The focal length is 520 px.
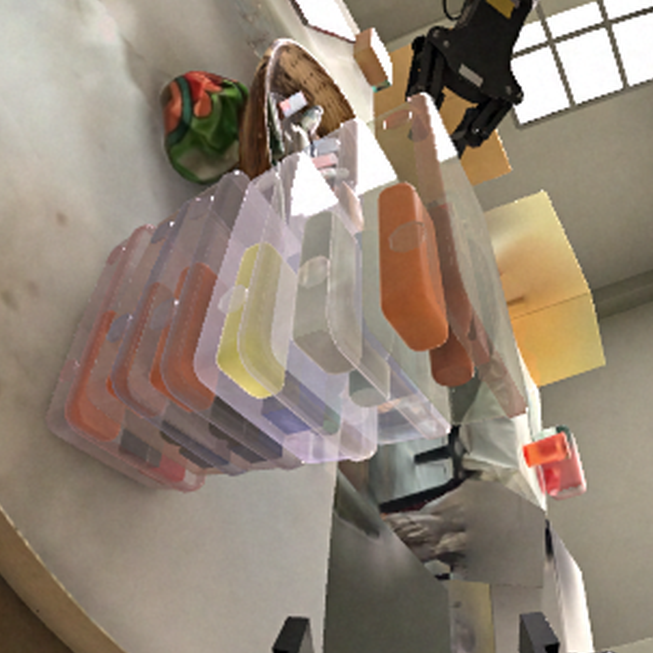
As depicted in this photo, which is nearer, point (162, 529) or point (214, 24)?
point (162, 529)

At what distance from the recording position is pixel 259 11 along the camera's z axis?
0.724 meters

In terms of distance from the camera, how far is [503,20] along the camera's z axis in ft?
1.065

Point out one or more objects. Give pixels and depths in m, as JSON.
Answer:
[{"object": "packed clear tub", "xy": [427, 302], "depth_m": 0.181}]

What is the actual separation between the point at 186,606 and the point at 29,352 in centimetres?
19.3

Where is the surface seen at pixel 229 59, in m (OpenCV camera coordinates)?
(-0.133, -0.334, 0.599)

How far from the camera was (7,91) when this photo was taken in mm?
294

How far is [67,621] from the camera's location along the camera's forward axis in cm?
20.7

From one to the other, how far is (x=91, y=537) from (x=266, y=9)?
78.5 centimetres

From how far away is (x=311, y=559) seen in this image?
463 millimetres

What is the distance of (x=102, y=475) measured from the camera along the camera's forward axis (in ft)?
0.990

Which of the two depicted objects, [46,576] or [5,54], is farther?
[5,54]

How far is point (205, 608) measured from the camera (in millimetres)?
332

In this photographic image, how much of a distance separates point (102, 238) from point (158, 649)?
0.283 meters

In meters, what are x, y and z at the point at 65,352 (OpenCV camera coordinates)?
(-0.166, 0.019, 0.305)

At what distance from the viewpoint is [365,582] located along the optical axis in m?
0.651

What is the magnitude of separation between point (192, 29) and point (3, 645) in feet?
1.985

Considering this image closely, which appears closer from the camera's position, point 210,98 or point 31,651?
point 31,651
